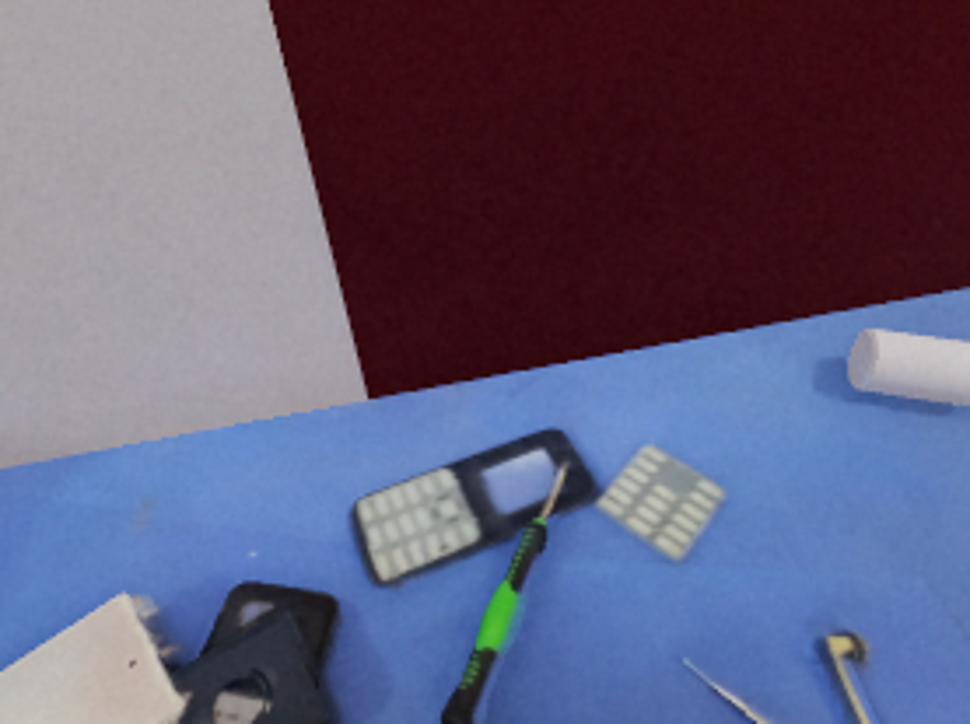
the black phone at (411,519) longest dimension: 11 cm
